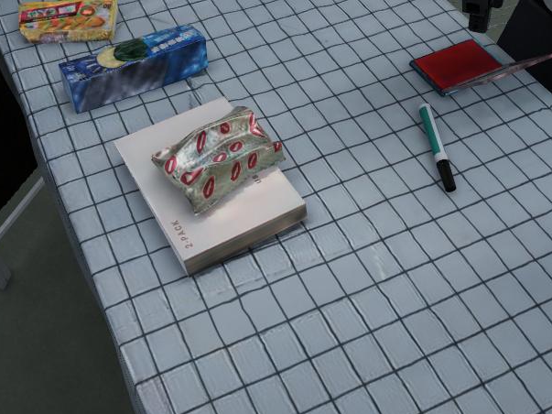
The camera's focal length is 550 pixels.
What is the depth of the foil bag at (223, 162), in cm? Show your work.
Actual span: about 8.6 cm
Endpoints: (200, 126), (237, 185)
Span in pixels = sqrt((237 - 200)^2 + (185 - 126)^2) = 70 px
Distance from the camera = focal length * actual span / span in pixels = 550 * 8.6 / 70 = 67.6 cm
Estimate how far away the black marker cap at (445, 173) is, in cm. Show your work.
Actual span: about 4.6 cm
Endpoints: (441, 159), (452, 192)
Span in pixels = sqrt((452 - 441)^2 + (192 - 159)^2) = 35 px
Distance from the camera = focal length * actual span / span in pixels = 550 * 4.6 / 35 = 72.3 cm
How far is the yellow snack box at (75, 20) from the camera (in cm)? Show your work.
Actual span: about 15.4 cm
Endpoints: (19, 23), (116, 19)
Span in pixels = sqrt((116 - 19)^2 + (23 - 19)^2) = 97 px
Distance from the camera = focal length * actual span / span in pixels = 550 * 15.4 / 97 = 87.3 cm
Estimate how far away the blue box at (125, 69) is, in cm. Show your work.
Actual span: about 21.4 cm
Endpoints: (64, 90), (205, 44)
Span in pixels = sqrt((205 - 64)^2 + (90 - 44)^2) = 148 px
Distance from the camera = focal length * actual span / span in pixels = 550 * 21.4 / 148 = 79.5 cm
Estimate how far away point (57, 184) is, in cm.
72.6
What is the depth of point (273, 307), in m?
0.626
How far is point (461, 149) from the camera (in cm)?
75.3
